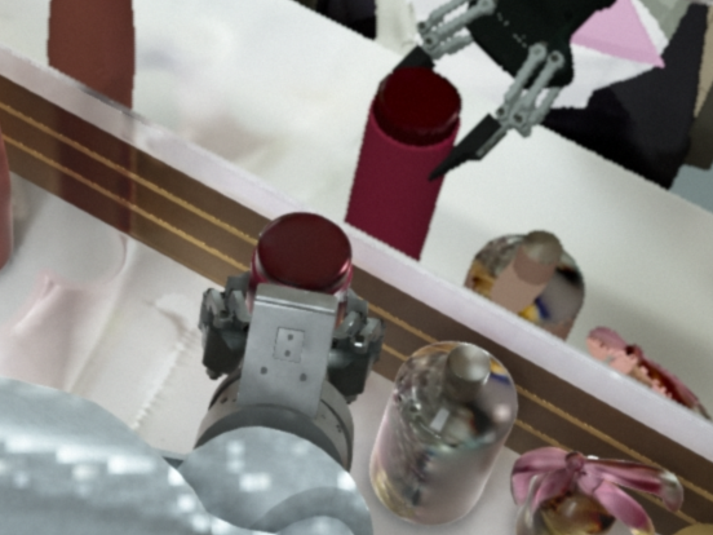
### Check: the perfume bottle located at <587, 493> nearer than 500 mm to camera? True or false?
false

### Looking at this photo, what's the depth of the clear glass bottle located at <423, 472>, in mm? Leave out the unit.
971

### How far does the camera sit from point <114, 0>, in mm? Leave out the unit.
949

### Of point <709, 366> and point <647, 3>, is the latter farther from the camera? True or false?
false

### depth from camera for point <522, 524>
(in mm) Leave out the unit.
1015

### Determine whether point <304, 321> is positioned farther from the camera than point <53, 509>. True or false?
true

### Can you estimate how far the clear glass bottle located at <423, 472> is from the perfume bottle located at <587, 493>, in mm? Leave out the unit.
106

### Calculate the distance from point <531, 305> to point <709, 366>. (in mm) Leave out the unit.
116

